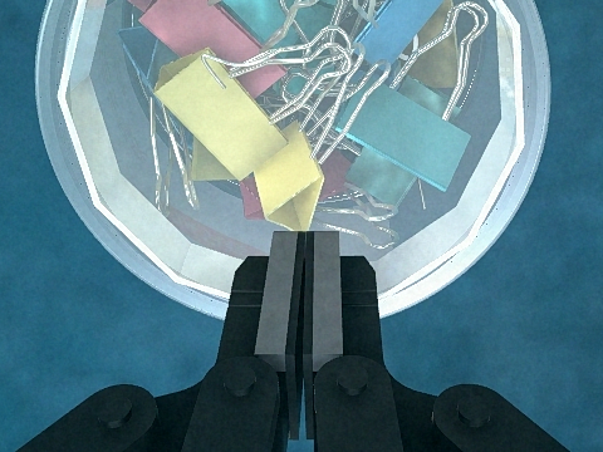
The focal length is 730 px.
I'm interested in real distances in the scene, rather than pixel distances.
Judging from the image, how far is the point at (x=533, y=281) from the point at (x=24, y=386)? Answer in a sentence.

The real-world distance between the point at (x=533, y=281) and the point at (x=24, y=386) is approximately 6.9 inches.

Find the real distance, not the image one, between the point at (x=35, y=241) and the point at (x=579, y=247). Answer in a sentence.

The estimated distance from the point at (x=579, y=247) to the point at (x=35, y=241) is 6.8 inches.

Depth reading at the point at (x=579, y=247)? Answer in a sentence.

From the viewpoint of this photo, the point at (x=579, y=247) is 9.0 inches away.

